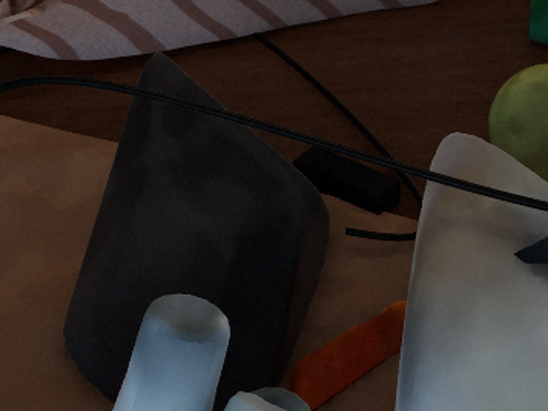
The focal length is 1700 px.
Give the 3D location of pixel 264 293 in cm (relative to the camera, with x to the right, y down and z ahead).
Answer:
(-0.4, 4.1, 79.7)

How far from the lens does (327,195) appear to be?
35.83 inches

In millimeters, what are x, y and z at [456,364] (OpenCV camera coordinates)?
(71, 61, 656)

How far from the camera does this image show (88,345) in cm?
80.2

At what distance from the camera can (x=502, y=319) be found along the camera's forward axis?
67.3 centimetres

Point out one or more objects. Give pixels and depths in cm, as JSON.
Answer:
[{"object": "yellow green ball", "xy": [533, 101], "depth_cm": 87.5}]

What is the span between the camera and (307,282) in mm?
833

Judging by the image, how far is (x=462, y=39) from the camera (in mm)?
1031

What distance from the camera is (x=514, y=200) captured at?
0.701 m

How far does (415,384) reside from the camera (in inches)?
25.76

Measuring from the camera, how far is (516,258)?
698mm
